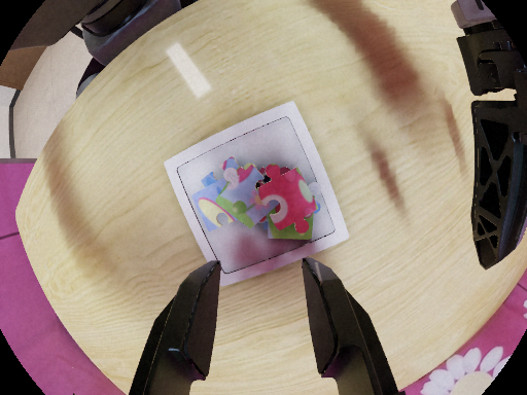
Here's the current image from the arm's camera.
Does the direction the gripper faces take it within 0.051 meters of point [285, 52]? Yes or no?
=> No.
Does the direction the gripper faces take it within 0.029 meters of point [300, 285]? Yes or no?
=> No.
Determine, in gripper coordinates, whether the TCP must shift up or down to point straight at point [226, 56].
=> Up.
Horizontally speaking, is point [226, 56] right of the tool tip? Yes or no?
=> No.
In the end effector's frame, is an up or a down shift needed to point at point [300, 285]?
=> Down.
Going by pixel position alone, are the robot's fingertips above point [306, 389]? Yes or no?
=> Yes.
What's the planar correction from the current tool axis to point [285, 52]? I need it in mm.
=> 18 millimeters right, 122 millimeters up.
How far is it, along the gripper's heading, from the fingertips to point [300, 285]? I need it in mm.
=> 40 millimeters.
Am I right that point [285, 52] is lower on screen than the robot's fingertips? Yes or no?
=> No.
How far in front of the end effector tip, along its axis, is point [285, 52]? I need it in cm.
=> 9.3 centimeters.
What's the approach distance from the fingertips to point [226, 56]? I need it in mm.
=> 96 millimeters.
